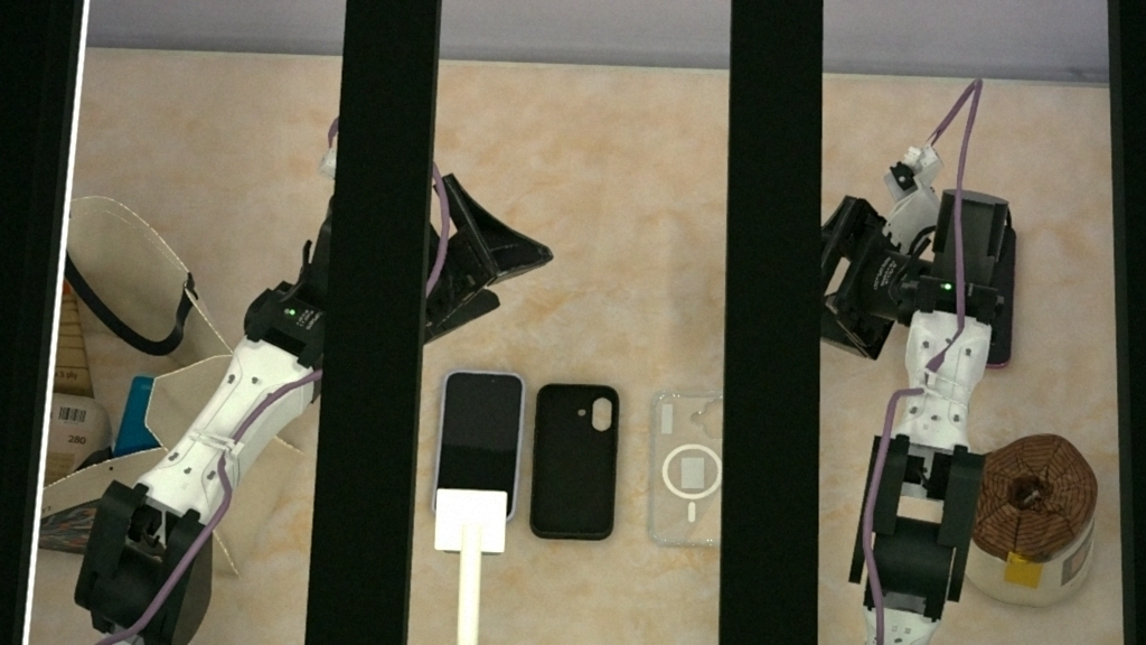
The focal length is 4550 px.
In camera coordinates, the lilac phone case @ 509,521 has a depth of 4.1 meters.
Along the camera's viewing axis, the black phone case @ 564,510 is 4.1 meters out.
